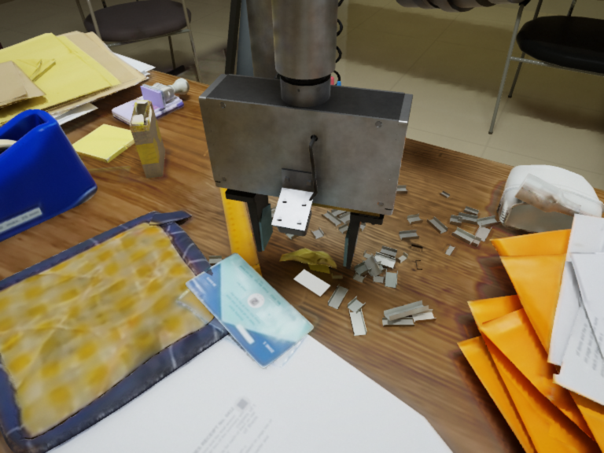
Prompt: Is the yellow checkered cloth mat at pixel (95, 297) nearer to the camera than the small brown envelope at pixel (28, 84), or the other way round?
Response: The yellow checkered cloth mat.

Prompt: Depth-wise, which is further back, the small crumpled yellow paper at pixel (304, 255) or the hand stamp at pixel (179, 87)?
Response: The hand stamp.

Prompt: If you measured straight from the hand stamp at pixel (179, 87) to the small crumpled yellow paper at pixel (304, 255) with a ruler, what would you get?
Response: 0.436 m.

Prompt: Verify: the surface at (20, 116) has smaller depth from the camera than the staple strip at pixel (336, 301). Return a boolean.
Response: False

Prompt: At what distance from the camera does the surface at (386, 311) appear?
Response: 0.403 m.

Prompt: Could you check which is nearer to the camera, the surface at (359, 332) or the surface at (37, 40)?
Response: The surface at (359, 332).

